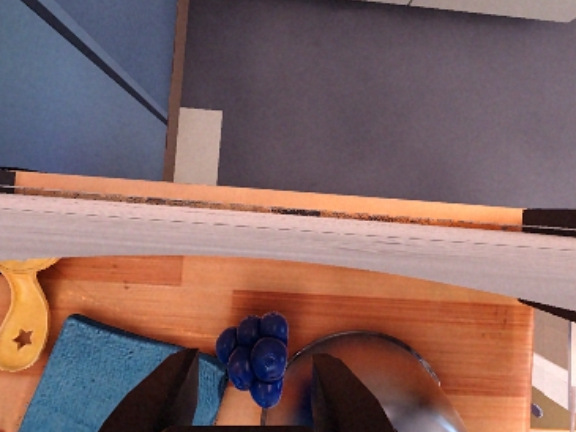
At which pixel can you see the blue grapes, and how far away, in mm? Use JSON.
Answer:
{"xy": [264, 371], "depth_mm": 121}

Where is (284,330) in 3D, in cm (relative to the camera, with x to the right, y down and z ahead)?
(-0.3, 5.7, 13.5)

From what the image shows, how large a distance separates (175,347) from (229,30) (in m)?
0.769

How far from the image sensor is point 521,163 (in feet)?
2.483

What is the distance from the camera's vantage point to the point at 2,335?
0.145m

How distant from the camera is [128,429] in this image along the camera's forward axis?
0.221 feet

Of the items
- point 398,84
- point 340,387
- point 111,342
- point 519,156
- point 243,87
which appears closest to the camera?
point 340,387

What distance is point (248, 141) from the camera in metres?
0.669

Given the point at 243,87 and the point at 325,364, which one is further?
the point at 243,87

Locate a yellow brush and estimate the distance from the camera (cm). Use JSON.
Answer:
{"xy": [18, 358], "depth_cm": 14.4}

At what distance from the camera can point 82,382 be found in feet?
0.481

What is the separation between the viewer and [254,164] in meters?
0.674

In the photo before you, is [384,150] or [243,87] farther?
[384,150]

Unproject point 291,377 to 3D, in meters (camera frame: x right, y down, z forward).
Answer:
(0.001, 0.093, 0.156)

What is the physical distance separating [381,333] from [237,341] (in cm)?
9.1

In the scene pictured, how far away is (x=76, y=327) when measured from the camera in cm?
14.3

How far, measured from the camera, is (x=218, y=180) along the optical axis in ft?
2.181

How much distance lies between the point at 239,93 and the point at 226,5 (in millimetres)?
242

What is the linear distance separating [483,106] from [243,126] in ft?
2.206
